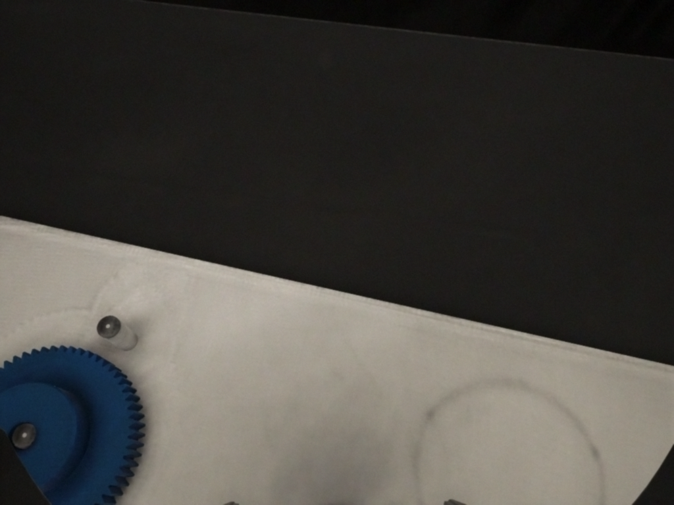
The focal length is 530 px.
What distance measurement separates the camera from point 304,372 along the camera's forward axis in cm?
19.2

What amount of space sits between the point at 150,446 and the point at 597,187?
207 mm

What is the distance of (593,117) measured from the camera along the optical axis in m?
0.247

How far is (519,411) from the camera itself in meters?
0.186

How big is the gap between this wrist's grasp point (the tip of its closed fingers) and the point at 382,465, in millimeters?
31

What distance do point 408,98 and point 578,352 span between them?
0.135m

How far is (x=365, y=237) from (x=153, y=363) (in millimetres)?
96

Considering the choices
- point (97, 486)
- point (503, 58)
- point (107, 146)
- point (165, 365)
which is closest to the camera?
point (97, 486)

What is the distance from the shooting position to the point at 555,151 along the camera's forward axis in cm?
23.9

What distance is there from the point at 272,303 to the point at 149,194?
77mm

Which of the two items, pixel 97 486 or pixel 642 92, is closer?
pixel 97 486

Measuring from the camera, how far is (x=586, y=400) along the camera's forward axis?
187mm

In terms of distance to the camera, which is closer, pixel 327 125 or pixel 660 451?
pixel 660 451

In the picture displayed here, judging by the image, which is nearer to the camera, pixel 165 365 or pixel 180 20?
pixel 165 365

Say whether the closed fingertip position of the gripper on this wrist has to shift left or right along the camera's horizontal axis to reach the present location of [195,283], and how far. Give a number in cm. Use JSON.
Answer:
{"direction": "left", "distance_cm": 5.6}

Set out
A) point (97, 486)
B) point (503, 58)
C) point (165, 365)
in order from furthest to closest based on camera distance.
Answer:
point (503, 58) > point (165, 365) > point (97, 486)

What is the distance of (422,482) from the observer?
0.176 metres

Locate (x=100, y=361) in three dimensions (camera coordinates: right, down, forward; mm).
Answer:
(-82, 38, 183)

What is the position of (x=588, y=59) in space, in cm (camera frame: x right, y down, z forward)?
(12.4, -9.5, 26.2)

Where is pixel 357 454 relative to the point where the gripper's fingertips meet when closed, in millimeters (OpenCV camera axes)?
(5, -6, 29)

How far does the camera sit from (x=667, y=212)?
0.741 ft

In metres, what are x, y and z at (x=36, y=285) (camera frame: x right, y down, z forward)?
(-0.117, 0.013, 0.206)

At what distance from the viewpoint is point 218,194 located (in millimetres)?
230

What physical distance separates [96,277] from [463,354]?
5.64 inches

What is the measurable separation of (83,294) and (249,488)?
0.319 feet

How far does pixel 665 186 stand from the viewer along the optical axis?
231 millimetres
